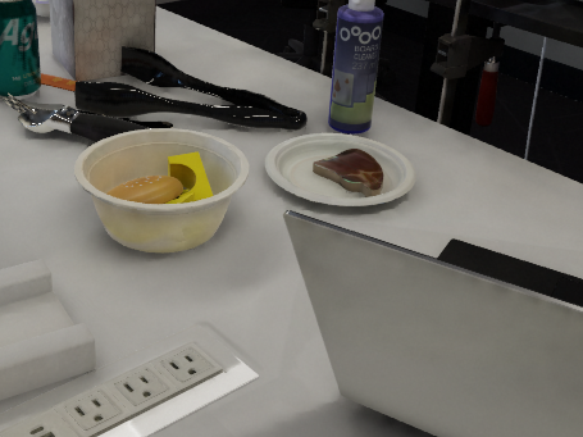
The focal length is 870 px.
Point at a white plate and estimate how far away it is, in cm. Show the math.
Location: (292, 171)
Opposite edges: (266, 169), (414, 169)
Apparent size = 414 − 266 = 148 px
True size ≈ 15.1 cm
Distance = focal length × true size ÷ apparent size = 870 × 15.1 ÷ 148 = 88.8 cm
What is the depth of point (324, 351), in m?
0.640
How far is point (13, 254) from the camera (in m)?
0.739
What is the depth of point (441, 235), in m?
0.796
